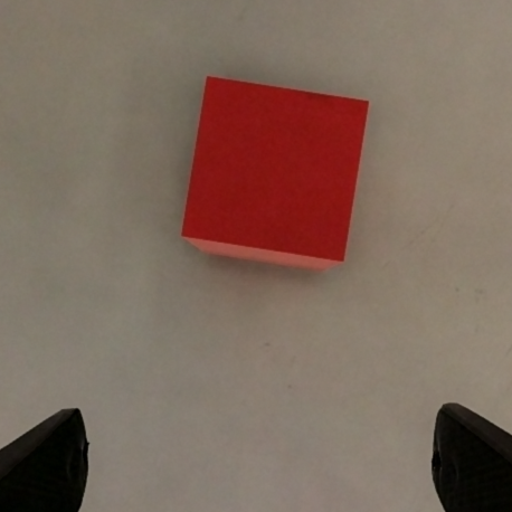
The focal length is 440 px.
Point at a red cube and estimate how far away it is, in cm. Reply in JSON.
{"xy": [276, 214], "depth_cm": 13.5}
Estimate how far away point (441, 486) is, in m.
0.11
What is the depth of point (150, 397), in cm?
18.5
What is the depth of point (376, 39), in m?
0.18
